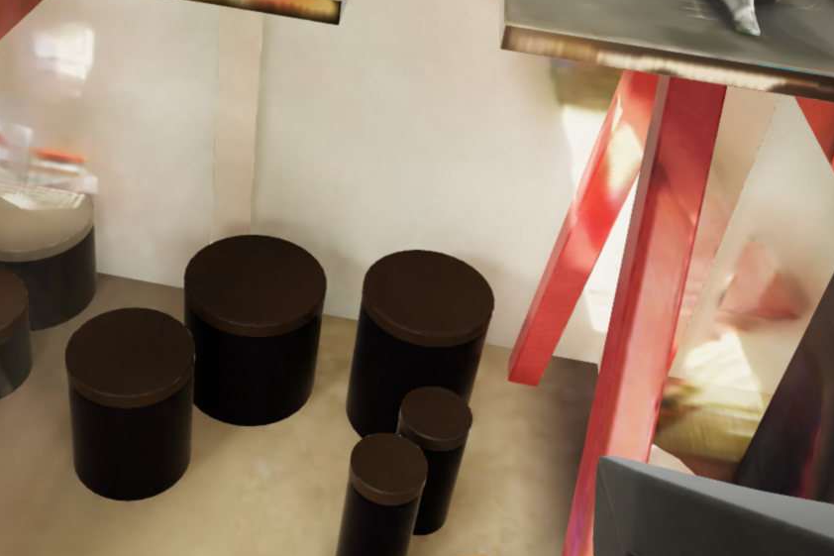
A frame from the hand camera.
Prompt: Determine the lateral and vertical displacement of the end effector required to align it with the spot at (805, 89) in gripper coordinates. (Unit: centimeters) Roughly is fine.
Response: Right 23 centimeters / up 2 centimeters

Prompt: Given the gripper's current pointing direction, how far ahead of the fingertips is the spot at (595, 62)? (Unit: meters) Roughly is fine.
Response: About 0.35 meters

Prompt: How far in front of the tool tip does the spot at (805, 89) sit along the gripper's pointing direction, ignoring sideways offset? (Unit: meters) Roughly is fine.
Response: About 0.34 meters

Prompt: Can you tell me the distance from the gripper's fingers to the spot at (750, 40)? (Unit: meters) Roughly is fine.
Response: About 0.42 meters

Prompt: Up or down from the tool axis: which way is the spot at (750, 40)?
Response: Up

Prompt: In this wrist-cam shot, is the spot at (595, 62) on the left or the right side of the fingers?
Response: Right

